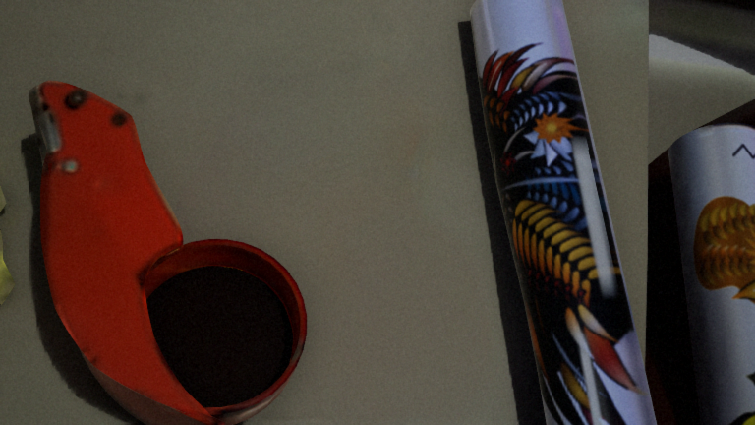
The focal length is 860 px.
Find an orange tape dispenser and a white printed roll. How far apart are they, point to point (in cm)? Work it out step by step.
Orange tape dispenser: at (105, 227), depth ≈ 35.4 cm
White printed roll: at (564, 195), depth ≈ 40.3 cm
Gap across the image ≈ 20.0 cm
Depth gap = 40.3 − 35.4 = 4.9 cm
Distance = √(gap across the image² + depth gap²) = √(20.0² + 4.9²) = 20.6 cm
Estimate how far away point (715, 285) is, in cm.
43.2
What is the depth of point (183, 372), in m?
0.366
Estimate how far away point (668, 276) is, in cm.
49.2
